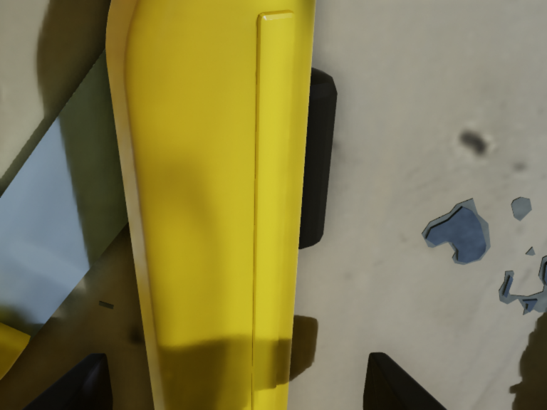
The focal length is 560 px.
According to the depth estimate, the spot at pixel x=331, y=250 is 11.2 cm from the camera.
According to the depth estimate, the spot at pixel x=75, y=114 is 9.0 cm from the camera.
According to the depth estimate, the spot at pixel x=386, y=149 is 10.1 cm from the camera.
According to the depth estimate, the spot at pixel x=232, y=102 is 7.1 cm from the camera.
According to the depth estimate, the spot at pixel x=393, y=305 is 12.0 cm from the camera.
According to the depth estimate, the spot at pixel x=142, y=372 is 12.6 cm from the camera.
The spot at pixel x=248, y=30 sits 6.7 cm from the camera.
